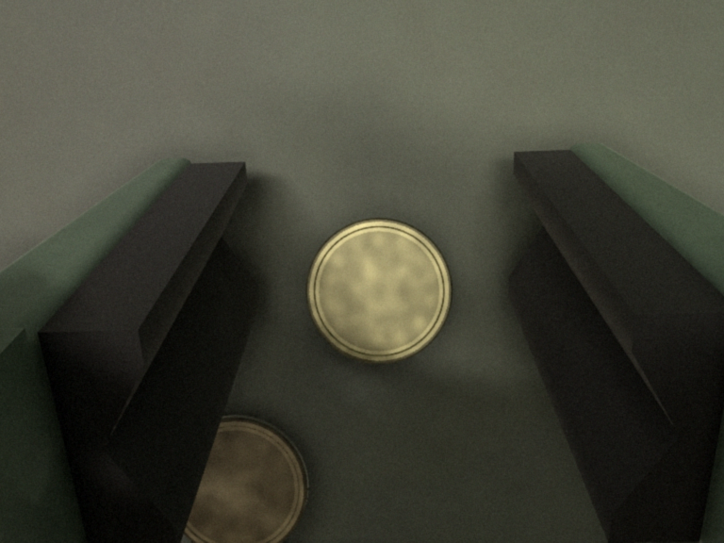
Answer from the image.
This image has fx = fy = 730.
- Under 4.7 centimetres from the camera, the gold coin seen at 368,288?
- no
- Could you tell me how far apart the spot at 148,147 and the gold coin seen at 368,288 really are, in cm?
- It comes to 4.1 centimetres.
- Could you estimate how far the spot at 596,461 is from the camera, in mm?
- About 65 millimetres.
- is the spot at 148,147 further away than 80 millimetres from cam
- yes
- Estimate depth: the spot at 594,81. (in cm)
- Approximately 11.2 centimetres.
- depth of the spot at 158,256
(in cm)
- I'd estimate 6.7 centimetres.
